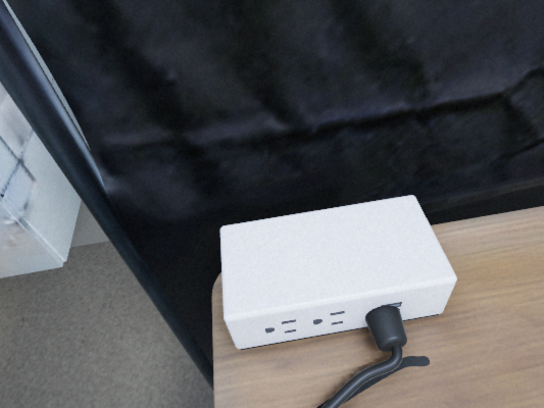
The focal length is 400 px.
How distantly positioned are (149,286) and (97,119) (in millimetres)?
183

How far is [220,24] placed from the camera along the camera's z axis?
223mm

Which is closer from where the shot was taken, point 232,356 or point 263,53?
point 263,53

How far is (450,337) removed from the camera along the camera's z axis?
0.831 feet

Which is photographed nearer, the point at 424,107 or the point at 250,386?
the point at 250,386

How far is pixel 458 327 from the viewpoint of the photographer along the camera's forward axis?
0.842ft

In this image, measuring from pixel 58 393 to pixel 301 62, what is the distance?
48.72 inches

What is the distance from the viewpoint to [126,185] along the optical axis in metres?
0.285

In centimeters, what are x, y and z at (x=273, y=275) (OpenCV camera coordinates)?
(0.1, 4.4, 24.3)

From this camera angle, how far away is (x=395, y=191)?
0.365m

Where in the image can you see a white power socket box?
(278, 294)

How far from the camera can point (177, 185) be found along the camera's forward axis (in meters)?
0.295

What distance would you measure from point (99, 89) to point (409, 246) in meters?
0.207

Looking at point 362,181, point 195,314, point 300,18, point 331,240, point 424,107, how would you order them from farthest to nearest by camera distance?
point 195,314 → point 362,181 → point 424,107 → point 331,240 → point 300,18

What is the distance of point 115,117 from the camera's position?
24.6 cm

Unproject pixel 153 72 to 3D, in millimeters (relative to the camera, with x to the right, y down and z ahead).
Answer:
(-68, -75, 232)

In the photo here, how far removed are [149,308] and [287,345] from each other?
1.114m

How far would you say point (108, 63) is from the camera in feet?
0.727
